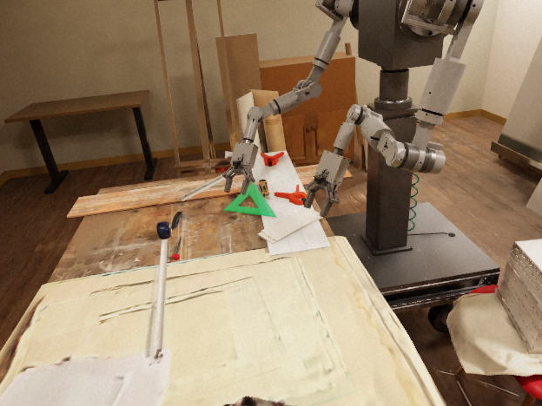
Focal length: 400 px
The green set square @ (253, 193) and pixel (22, 282) are 5.7 ft apart.
The distance separating the cream cloth @ (503, 347) and the white strip @ (282, 231) is roughly 2.5 ft.
Between the green set square @ (253, 193) and the cream cloth @ (503, 347), the lens is nearest to the cream cloth.
